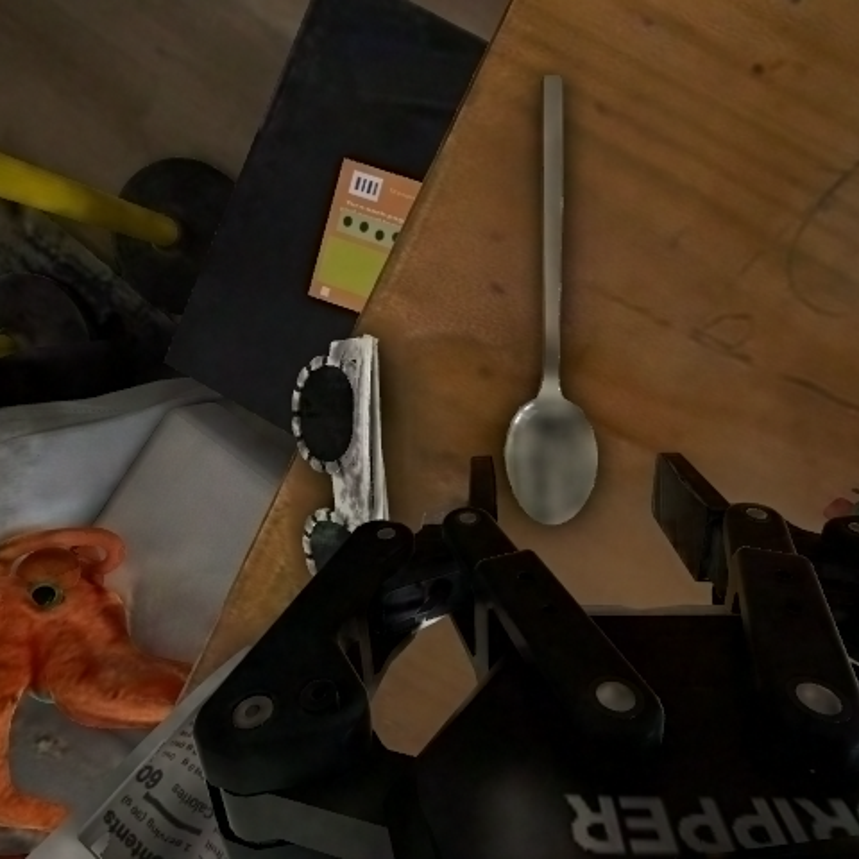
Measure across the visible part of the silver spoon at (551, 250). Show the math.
Real size ~ 16.4 cm
Edges: (551, 75), (551, 524)
Size in pixels = 524 - 75 = 449 px
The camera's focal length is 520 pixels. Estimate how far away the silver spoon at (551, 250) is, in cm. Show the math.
Distance = focal length * real size / size in pixels = 520 * 16.4 / 449 = 19.0 cm
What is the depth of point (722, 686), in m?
0.07
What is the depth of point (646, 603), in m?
0.21
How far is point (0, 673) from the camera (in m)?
0.65
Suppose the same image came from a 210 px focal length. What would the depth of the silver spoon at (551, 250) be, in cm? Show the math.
Distance = focal length * real size / size in pixels = 210 * 16.4 / 449 = 7.7 cm
